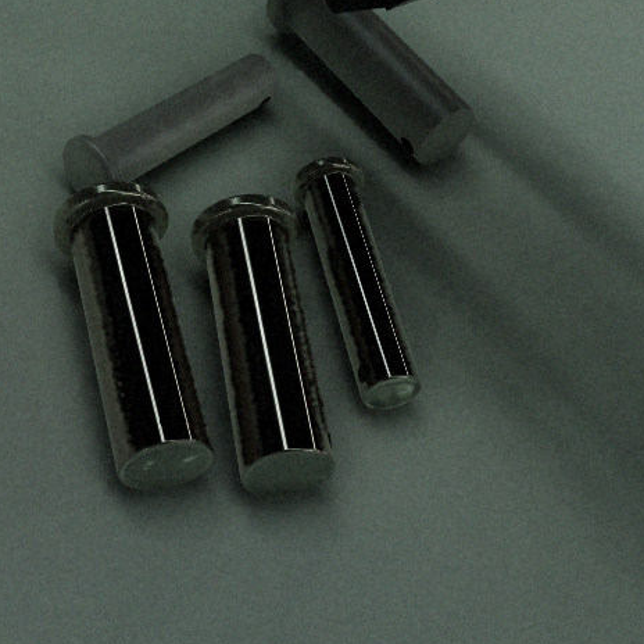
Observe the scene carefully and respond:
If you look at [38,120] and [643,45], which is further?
[643,45]

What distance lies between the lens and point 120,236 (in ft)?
0.856

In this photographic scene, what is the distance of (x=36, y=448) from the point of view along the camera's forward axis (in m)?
0.251

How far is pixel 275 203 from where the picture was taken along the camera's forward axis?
0.897 feet

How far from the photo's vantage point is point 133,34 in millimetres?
340

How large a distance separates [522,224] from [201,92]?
91 millimetres

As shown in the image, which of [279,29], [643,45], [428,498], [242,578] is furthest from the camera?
[643,45]

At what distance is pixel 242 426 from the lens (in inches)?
9.71

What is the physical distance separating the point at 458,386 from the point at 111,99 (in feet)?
0.397

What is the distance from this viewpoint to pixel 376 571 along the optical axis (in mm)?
249

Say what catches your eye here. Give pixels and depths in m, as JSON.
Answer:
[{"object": "thick pin", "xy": [347, 47], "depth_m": 0.326}, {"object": "silver metal pin", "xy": [136, 382], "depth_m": 0.242}, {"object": "thin pin", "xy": [140, 142], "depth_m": 0.292}]

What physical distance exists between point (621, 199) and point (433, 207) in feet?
0.181

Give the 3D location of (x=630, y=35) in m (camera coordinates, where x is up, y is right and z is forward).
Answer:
(0.091, 0.098, 0.386)

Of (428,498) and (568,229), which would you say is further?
(568,229)

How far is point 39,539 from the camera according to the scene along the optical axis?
0.239 metres

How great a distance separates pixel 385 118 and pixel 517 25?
0.079 m

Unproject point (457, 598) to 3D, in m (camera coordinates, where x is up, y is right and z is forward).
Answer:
(-0.056, 0.027, 0.249)

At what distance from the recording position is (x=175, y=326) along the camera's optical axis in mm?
254
